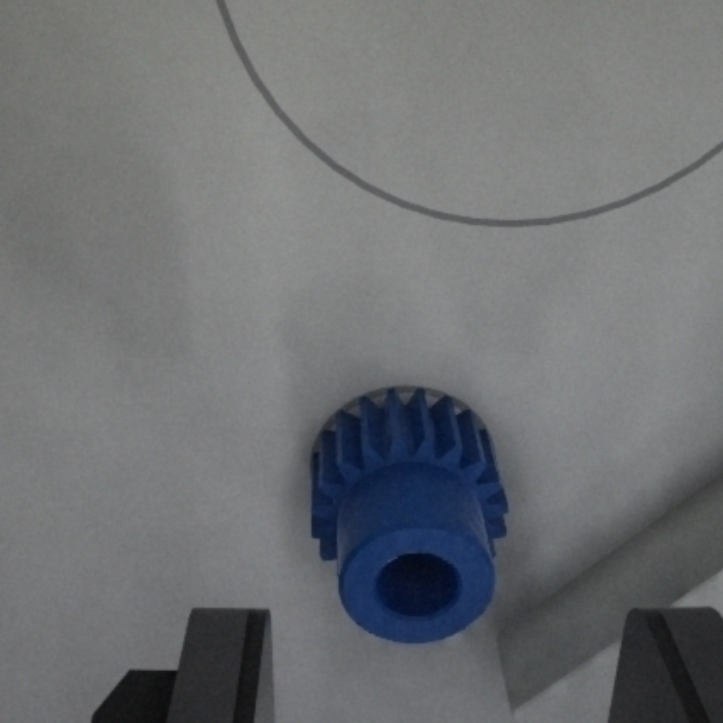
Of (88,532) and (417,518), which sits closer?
(417,518)

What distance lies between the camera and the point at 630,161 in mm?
108

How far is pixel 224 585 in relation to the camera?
13.2 cm

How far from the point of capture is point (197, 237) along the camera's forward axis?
0.360 ft

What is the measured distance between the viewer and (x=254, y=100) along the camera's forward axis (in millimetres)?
103

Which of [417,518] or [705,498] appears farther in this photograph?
[705,498]

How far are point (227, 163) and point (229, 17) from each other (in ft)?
0.047

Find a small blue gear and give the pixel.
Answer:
[369, 512]

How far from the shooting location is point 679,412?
0.400 feet

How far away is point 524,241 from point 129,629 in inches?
2.83

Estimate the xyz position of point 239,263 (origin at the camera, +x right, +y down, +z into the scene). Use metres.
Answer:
(-0.013, -0.011, 0.111)

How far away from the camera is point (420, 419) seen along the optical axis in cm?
11.3

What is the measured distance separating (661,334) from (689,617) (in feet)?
0.125

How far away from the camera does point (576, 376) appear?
0.119m

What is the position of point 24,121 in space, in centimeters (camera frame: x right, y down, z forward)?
(-3.4, -2.4, 10.3)

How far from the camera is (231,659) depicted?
0.083m
